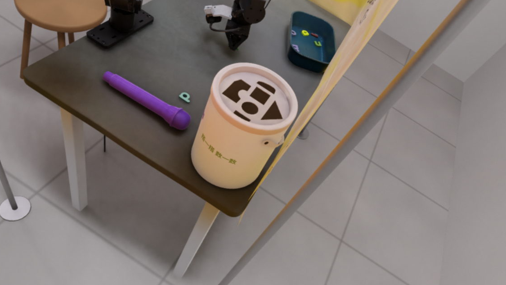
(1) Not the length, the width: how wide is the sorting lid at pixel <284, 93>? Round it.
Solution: 18 centimeters.
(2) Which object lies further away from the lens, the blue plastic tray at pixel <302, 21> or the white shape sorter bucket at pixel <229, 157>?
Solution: The blue plastic tray.
